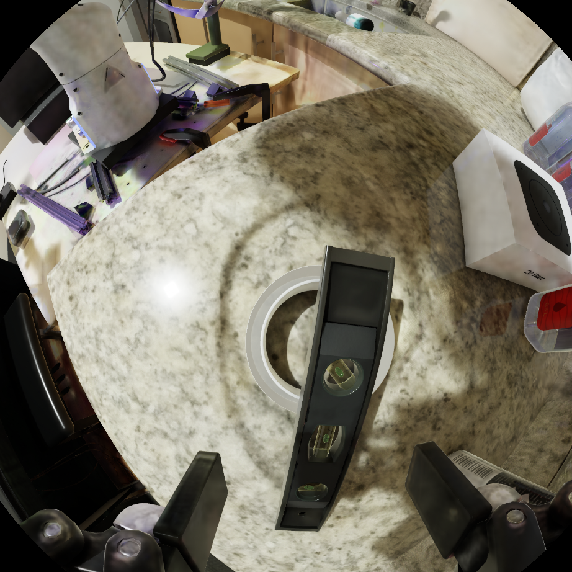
The black bar seen at 318,476 and the point at 254,448: how much farther off is the second one? Use centimetres. Tell me briefly. Answer: The gap is 3.4 centimetres.
Given the point at 516,192 and the point at 425,97, return the one closer to the camera. Tell me briefly. Answer: That's the point at 516,192.
Is the point at 497,237 nearer the camera than the point at 436,48 is? Answer: Yes.
How far is the point at 421,388 from where the picture was taken? Use centimetres. Tell me briefly. Answer: Maybe 17.3 centimetres.
Camera-to-point at 513,296 range? Use centimetres. Tell me briefly. Answer: I'd estimate 19.3 centimetres.
Give me the direct distance from the point at 254,448 to the black bar seen at 318,476. Use centimetres. Tell me briefly. Answer: It's about 5.6 centimetres.
